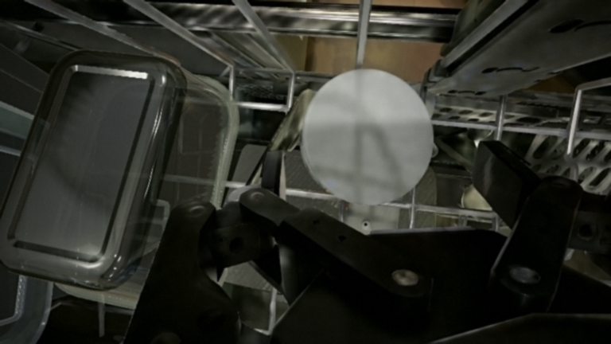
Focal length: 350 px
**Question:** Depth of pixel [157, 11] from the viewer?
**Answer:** Roughly 137 mm.

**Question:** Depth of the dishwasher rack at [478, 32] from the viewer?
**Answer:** Roughly 120 mm.

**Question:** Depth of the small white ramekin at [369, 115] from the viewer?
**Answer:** Roughly 189 mm.

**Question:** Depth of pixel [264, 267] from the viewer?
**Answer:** Roughly 119 mm.

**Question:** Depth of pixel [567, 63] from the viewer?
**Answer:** Roughly 139 mm.

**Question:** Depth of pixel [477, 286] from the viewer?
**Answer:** Roughly 82 mm.

